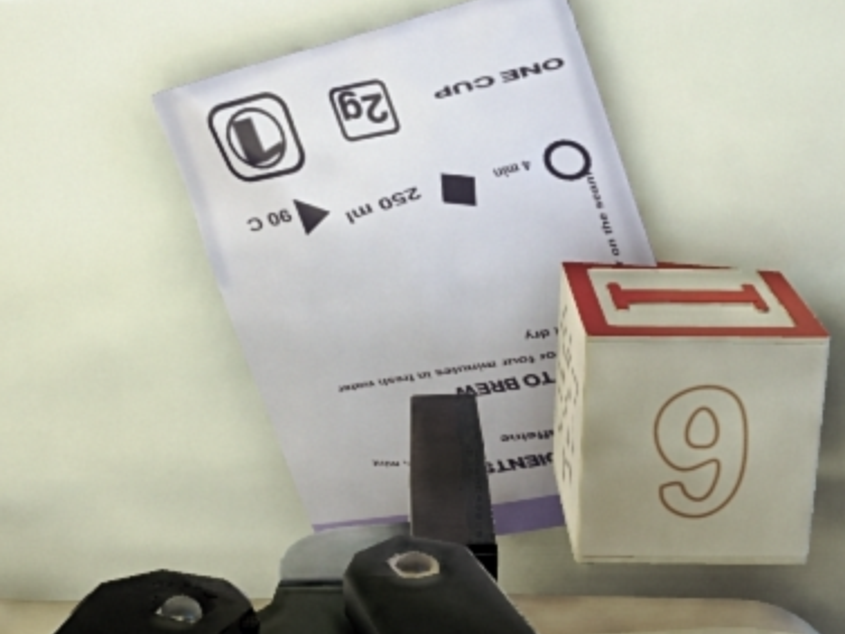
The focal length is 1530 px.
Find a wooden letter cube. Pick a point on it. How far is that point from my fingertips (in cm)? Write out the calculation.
Where the fingertips would meet: at (671, 471), depth ≈ 17.3 cm
Wooden letter cube: at (716, 350), depth ≈ 18.0 cm
Forward = object depth − fingertip depth = 18.0 − 17.3 = 0.7 cm
Right of the fingertips ≈ 0.7 cm
Down from the fingertips ≈ -1.3 cm
Straight-line distance = √(forward² + right² + down²) = √(0.7² + 0.7² + (-1.3)²) = 1.6 cm
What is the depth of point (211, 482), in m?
0.24
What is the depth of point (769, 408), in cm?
18.3
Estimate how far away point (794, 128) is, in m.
0.20
